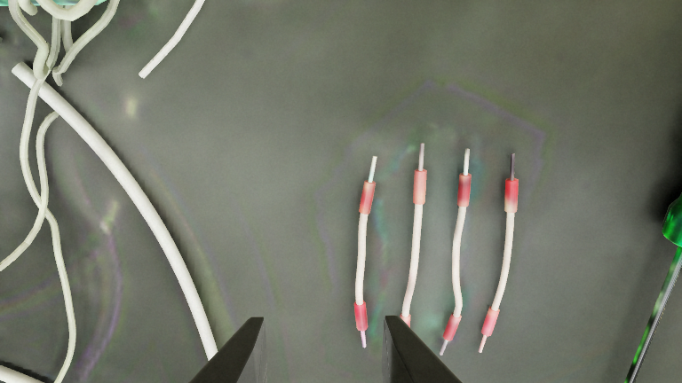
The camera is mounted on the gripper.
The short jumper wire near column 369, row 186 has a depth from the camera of 16.6 cm.
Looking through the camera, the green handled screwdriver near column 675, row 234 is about 16.6 cm away.
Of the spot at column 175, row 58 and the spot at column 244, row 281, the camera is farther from the spot at column 244, row 281.
